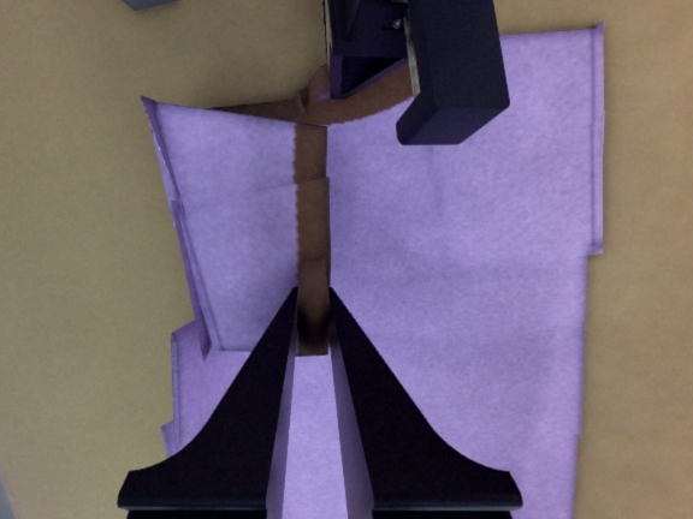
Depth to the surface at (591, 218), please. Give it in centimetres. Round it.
It's about 20 centimetres away.
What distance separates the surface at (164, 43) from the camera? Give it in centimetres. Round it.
It's about 18 centimetres away.
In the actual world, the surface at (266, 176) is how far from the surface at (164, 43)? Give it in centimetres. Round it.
Best guess: 16 centimetres.
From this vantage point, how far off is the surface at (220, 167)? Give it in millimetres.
The surface at (220, 167) sits about 123 millimetres away.
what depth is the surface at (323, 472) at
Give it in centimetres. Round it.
About 26 centimetres from the camera.
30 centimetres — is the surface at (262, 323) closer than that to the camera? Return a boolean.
True
